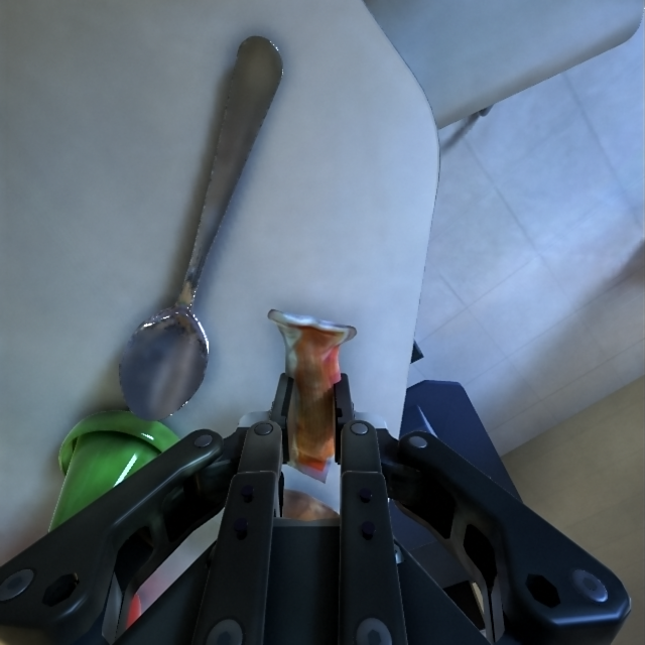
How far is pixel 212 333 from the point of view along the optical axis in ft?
0.54

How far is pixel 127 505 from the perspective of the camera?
0.269ft

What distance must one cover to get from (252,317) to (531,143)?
908mm

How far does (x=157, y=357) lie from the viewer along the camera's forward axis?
159 mm

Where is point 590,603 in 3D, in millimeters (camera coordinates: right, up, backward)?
(52, -54, -62)

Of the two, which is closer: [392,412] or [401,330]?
[401,330]

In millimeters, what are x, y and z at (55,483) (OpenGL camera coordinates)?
(-171, -103, -207)

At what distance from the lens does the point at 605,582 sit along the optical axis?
6.6 cm

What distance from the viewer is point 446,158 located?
77.8 centimetres

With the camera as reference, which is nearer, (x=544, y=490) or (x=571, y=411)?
(x=571, y=411)

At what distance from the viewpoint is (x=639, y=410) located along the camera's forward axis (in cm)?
110.6

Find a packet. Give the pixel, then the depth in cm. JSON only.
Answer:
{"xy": [316, 445], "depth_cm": 15.2}

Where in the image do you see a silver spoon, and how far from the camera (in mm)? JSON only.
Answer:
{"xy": [167, 356], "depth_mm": 161}

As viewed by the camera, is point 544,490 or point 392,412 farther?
point 544,490

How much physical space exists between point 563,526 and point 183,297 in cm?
184.2

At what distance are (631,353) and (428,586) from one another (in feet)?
4.37

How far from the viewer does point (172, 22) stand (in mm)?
114

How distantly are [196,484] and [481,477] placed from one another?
8.7 cm

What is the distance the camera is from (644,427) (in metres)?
1.14
